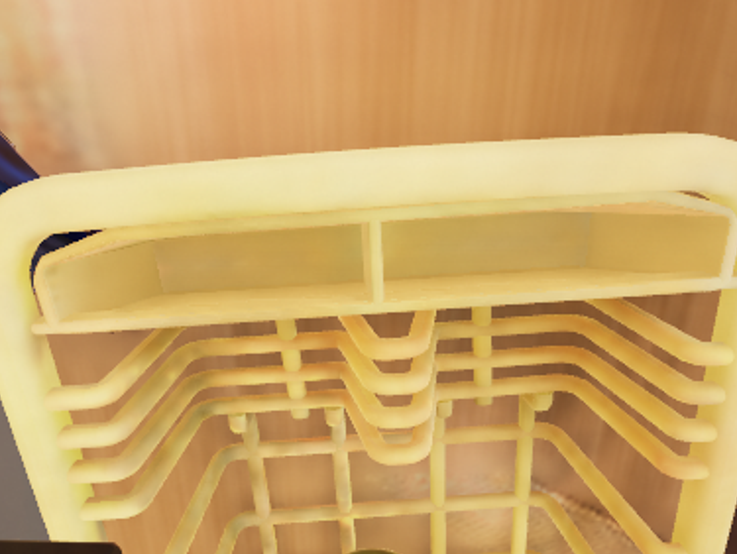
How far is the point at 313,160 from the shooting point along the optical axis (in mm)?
82

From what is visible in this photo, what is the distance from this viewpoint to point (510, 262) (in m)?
0.13

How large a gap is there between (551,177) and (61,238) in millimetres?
93

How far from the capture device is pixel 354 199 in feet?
0.27

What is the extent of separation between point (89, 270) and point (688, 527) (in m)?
0.12

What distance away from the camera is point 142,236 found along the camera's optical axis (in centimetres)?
8.3

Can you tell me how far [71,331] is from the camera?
87mm

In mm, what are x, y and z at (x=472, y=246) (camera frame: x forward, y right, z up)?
(126, 23, 6)

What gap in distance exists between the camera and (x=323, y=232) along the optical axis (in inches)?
4.86

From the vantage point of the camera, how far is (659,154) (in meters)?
0.08

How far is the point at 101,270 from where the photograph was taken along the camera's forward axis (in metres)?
0.10

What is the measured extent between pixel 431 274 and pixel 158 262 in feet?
0.20

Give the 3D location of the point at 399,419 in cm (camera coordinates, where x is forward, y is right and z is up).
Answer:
(10.7, 0.6, -2.9)

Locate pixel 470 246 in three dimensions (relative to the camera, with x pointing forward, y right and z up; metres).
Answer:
(0.126, 0.022, 0.006)

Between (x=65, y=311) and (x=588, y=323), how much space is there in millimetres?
108

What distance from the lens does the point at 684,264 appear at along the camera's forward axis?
3.85 inches
